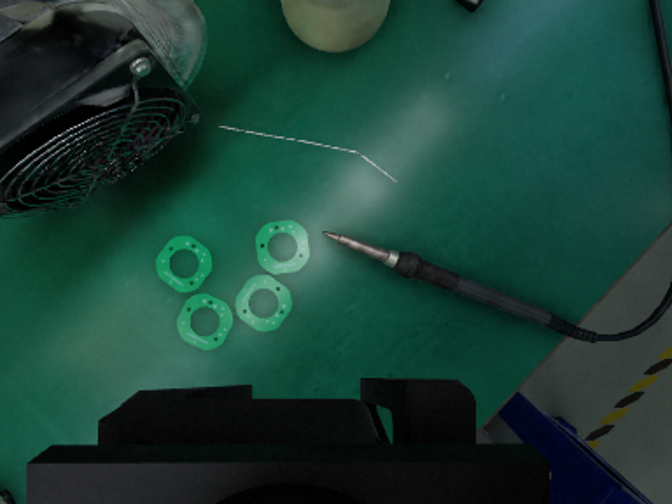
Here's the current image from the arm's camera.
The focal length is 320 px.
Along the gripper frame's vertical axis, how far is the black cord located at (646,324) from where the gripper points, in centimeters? up: 1.9 cm
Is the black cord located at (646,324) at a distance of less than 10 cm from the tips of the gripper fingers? no
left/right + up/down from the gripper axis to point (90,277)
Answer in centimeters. left: 17.4 cm / up: 5.4 cm
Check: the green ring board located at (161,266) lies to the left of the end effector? yes
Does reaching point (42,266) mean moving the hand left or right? left
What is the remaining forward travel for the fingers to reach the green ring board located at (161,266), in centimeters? around 8.3 cm
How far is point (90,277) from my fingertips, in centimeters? around 20.1 cm
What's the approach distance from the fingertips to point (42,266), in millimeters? around 87 mm
